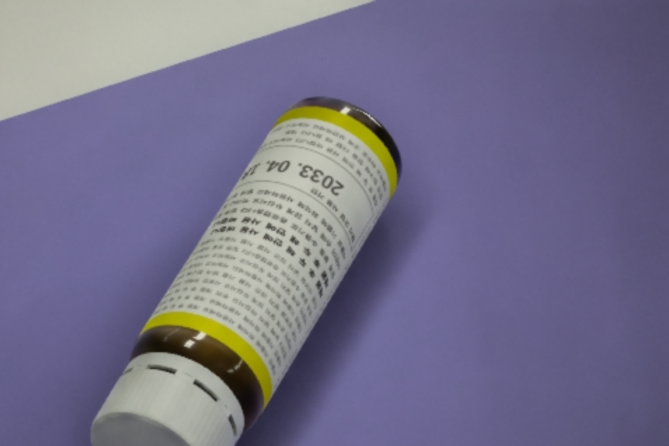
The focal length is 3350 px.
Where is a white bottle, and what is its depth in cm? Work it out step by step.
Pixel: (326, 218)
Edges: (215, 216), (334, 292)
Size in the image = sqrt((334 - 215)**2 + (292 - 216)**2) = 141 px
Physical size ~ 2.4 cm
Distance = focal length * physical size / size in the image = 3350 * 2.4 / 141 = 57.0 cm
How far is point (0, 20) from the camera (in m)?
0.624
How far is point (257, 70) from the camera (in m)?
0.614
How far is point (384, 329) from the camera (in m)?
0.572
